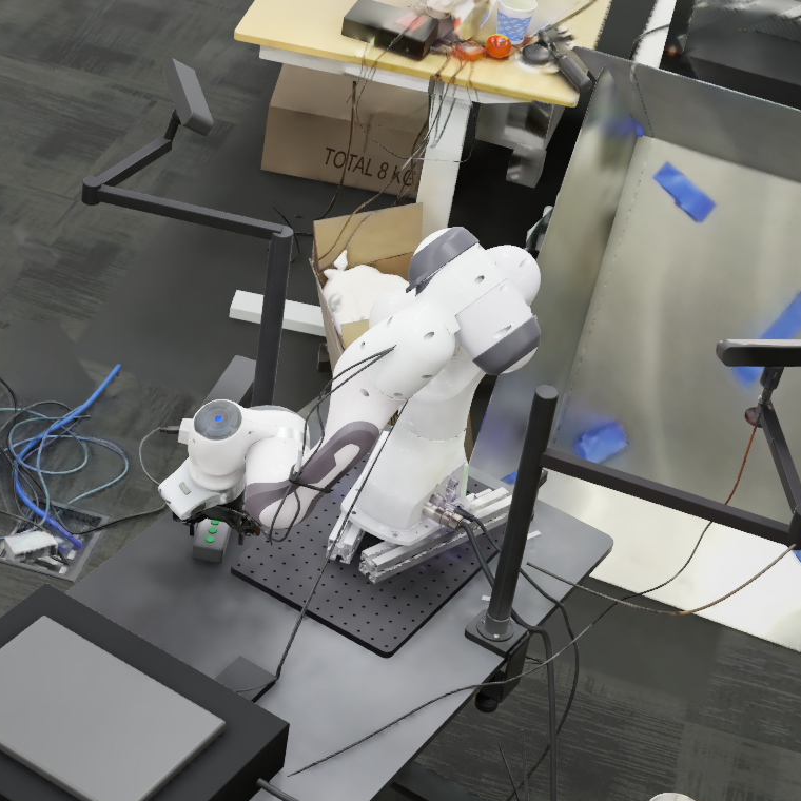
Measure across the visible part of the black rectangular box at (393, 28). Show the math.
Actual size ≈ 24.8 cm
Opposite edges: (345, 14), (451, 45)
Apparent size = √((451 - 345)² + (45 - 14)²) = 110 px
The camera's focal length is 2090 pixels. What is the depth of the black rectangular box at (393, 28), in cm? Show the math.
Depth = focal length × actual size / apparent size = 2090 × 24.8 / 110 = 471.2 cm
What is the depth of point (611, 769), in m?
4.102
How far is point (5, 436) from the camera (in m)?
4.632
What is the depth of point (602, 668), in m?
4.327
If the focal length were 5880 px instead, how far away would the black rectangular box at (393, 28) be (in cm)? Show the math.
Depth = focal length × actual size / apparent size = 5880 × 24.8 / 110 = 1325.7 cm
